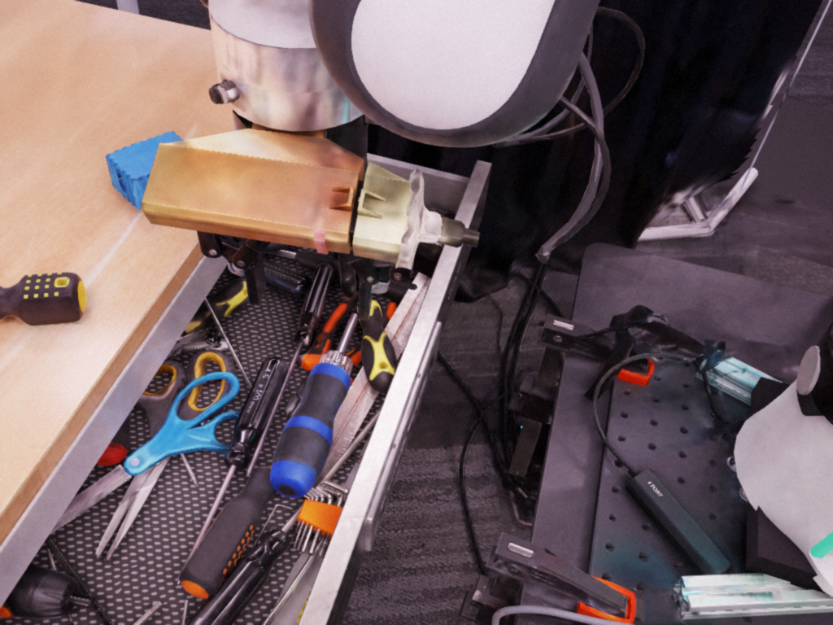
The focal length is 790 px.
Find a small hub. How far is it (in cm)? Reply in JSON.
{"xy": [653, 503], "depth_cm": 61.0}
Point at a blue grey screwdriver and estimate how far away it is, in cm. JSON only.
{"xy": [302, 440], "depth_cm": 59.7}
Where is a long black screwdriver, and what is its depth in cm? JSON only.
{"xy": [254, 417], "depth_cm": 62.7}
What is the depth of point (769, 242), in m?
2.059
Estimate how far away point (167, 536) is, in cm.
58.3
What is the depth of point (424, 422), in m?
1.590
